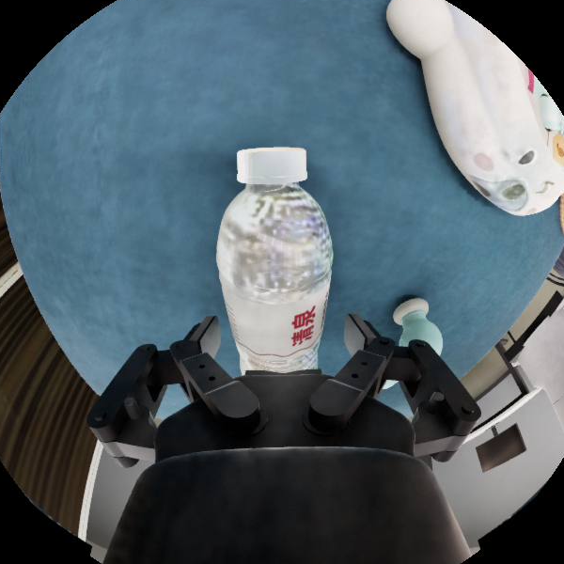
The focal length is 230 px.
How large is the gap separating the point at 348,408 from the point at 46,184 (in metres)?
0.247

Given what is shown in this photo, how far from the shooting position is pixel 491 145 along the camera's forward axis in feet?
0.236

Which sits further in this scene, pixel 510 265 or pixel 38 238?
pixel 510 265

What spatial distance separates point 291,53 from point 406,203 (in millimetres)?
117

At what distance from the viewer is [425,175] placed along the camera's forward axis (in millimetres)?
118

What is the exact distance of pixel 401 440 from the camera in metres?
0.048

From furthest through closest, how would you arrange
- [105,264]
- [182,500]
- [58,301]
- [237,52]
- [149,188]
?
[58,301], [105,264], [149,188], [237,52], [182,500]

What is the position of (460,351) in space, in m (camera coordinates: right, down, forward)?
(0.255, 0.097, 0.245)

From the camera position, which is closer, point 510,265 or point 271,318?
point 271,318

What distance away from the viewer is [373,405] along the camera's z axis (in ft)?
0.209

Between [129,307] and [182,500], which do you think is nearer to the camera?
[182,500]

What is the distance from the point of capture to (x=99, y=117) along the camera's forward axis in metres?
0.085

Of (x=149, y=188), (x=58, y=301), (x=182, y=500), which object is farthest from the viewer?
(x=58, y=301)

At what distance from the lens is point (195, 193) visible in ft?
0.413

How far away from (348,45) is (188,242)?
161 mm

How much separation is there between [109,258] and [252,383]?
0.159 meters

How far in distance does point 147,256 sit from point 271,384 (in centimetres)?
13.4

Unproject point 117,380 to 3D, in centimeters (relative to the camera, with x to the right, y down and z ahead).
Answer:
(-6.7, 4.0, 7.0)

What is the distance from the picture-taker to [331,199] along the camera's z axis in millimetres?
131

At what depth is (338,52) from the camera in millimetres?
76

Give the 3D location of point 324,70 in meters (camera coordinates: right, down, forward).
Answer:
(0.023, -0.115, 0.084)

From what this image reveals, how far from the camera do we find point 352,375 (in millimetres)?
73

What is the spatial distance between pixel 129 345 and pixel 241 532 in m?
0.270
